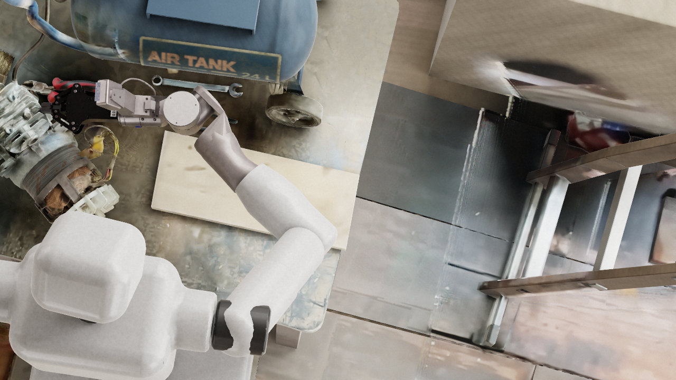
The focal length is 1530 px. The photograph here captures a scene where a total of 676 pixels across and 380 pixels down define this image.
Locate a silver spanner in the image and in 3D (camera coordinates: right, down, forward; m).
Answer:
(235,94), at (-0.205, -0.191, 3.063)

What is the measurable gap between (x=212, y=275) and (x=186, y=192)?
17.2 cm

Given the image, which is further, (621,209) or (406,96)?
(406,96)

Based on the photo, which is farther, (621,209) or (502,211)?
(502,211)

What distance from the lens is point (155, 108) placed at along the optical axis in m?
2.77

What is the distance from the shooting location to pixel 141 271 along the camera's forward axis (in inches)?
91.81

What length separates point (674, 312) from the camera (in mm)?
3745

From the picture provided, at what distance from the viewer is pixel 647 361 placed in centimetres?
370.5

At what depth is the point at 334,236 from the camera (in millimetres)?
2723

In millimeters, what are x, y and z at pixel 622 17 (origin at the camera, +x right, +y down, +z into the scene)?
(587, -356, 3145)

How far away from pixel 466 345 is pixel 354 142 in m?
0.85

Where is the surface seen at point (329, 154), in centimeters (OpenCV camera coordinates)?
(-1.6, -7.1, 305.2)

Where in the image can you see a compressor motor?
[63, 171]

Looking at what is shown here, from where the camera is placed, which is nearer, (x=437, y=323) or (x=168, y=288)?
(x=168, y=288)

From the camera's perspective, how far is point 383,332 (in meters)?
3.69

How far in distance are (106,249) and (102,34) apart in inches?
27.52

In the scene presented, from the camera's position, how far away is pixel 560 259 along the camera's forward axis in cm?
376.6

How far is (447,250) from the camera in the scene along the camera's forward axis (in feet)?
12.32

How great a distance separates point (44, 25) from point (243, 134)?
1.519 ft
